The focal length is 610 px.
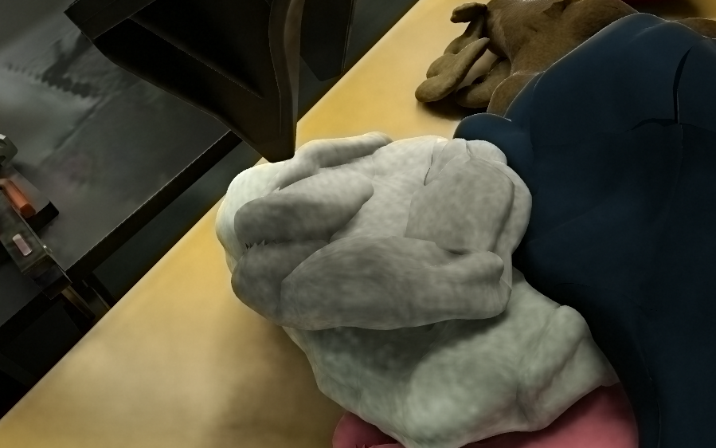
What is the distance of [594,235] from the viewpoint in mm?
243

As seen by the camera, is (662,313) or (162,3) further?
(662,313)

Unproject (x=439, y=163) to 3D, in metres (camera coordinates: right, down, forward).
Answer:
(0.036, -0.028, 0.276)

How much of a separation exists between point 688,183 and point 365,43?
4.710 feet

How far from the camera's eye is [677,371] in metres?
0.191

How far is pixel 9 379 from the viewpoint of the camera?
475mm

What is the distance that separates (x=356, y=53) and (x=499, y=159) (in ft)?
4.484

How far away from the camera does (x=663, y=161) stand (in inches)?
9.48

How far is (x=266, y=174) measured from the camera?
0.943 feet

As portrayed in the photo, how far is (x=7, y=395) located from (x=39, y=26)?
0.315 meters

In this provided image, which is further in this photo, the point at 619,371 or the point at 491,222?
the point at 491,222

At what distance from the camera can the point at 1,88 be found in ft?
1.507

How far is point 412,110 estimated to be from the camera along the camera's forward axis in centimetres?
42.0

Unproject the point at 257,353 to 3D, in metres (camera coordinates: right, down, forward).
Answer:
(-0.055, 0.071, 0.331)

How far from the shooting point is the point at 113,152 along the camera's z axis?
40.5 centimetres

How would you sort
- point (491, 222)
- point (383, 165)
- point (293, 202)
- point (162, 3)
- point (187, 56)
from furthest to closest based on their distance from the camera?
point (383, 165), point (293, 202), point (491, 222), point (187, 56), point (162, 3)

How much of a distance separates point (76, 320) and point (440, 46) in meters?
0.316
